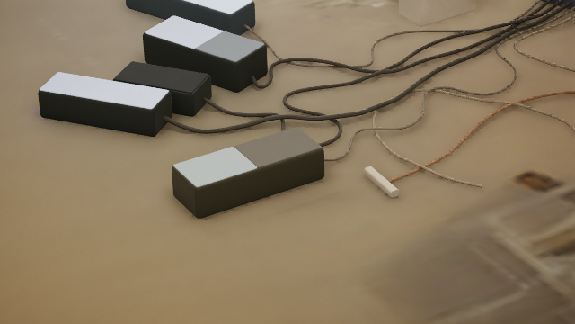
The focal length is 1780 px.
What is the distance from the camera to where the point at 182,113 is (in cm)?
165.9

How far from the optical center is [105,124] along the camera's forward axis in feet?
5.376

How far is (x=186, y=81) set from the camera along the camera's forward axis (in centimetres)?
166.5

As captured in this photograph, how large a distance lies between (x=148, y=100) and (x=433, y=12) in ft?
1.128

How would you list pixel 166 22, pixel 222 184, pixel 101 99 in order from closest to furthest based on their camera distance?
pixel 222 184 → pixel 101 99 → pixel 166 22

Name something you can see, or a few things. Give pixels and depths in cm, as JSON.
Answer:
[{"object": "rectangular electronic block", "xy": [121, 115], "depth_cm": 162.7}, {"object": "off-white bar", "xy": [378, 180], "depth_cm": 153.7}]

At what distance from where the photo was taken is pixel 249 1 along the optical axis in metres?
1.805

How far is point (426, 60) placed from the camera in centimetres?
173.6

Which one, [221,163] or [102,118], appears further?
[102,118]

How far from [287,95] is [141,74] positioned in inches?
5.46

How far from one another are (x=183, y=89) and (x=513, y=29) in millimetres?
356

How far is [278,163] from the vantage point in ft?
4.990

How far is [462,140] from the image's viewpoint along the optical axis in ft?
5.251

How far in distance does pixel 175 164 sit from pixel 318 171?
4.93 inches

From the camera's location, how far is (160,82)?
166.5cm

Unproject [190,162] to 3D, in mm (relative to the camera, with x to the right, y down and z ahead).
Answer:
(-82, 0, 1523)

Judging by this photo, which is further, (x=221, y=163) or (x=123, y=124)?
(x=123, y=124)

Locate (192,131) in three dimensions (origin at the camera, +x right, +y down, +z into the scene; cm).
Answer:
(-8.7, -2.7, 162.9)
